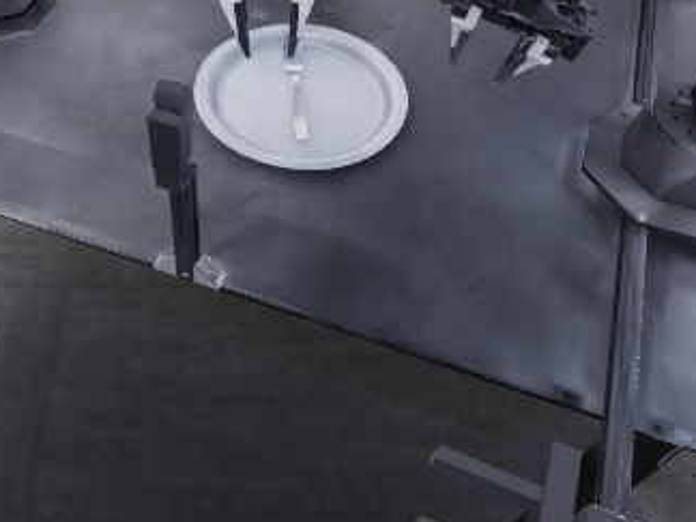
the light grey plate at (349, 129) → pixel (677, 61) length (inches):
19
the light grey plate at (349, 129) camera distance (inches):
36
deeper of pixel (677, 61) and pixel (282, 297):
pixel (677, 61)
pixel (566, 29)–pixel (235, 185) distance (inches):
15
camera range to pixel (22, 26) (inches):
38
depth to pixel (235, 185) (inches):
33
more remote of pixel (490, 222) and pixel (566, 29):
pixel (490, 222)
